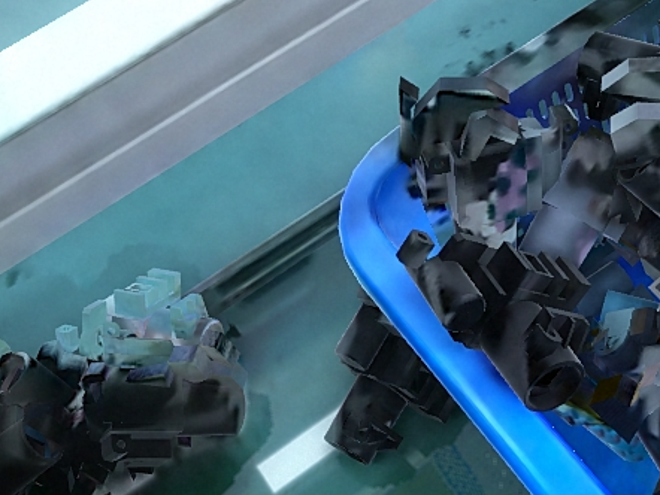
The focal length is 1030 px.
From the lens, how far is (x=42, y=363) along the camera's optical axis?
1.696 ft

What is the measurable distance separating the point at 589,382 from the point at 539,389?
0.073ft

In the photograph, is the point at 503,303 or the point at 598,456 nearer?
the point at 503,303

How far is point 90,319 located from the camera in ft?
1.807

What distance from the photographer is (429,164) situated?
16.75 inches

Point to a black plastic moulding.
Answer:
[526, 336]

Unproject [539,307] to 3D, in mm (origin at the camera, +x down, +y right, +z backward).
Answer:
(23, 81, -395)

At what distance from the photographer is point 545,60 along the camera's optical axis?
1.563ft

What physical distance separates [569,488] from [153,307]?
27.5 centimetres

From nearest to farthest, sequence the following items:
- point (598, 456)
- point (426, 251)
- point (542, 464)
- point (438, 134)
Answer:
1. point (542, 464)
2. point (426, 251)
3. point (438, 134)
4. point (598, 456)

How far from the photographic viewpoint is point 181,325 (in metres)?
0.548

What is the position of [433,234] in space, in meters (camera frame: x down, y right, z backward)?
(-0.006, 0.050, -0.497)

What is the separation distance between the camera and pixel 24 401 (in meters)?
0.505

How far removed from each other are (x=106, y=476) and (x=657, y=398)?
291 millimetres

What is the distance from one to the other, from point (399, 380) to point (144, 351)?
130mm

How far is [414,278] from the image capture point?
401mm

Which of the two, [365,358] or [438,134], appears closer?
[438,134]

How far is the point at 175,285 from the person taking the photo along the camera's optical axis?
0.582 metres
